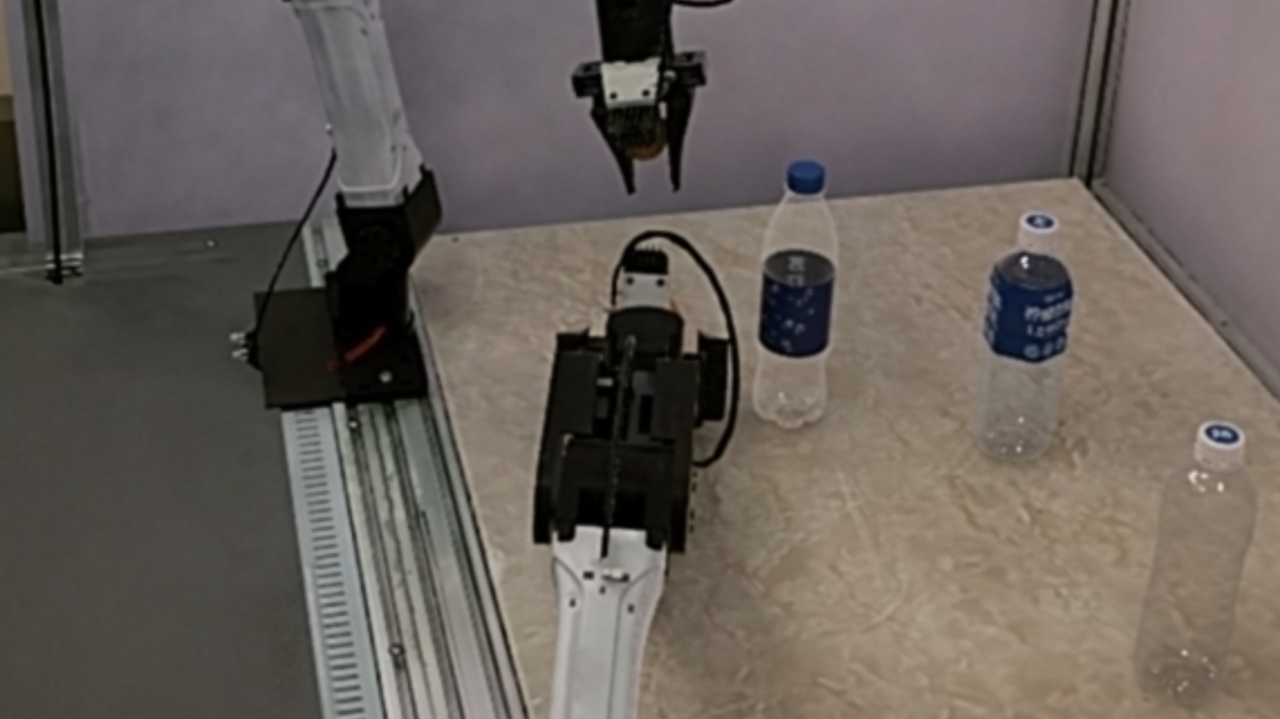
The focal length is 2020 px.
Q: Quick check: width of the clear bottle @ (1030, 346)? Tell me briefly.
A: Roughly 0.07 metres.
